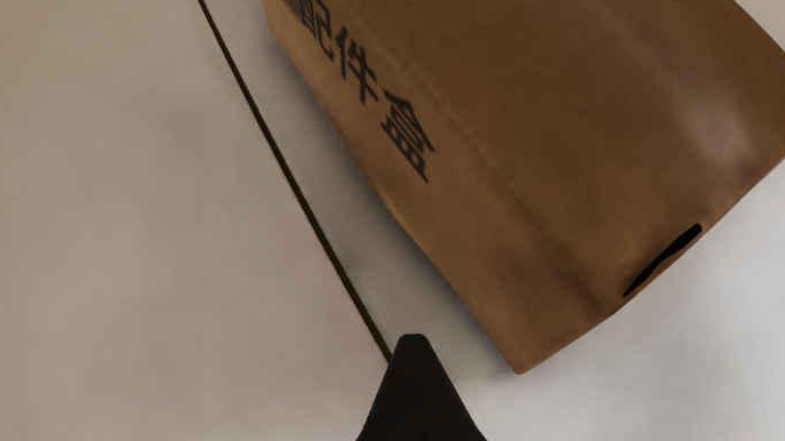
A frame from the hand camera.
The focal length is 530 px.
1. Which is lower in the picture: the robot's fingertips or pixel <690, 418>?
Pixel <690, 418>
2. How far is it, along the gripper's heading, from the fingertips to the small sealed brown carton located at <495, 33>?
Approximately 53 mm
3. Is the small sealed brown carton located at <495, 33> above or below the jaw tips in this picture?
Above
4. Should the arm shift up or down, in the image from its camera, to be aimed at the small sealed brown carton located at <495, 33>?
Up
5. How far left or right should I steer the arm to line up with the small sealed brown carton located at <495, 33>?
Right: 20 mm
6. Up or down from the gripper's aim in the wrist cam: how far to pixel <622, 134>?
Up: 33 mm
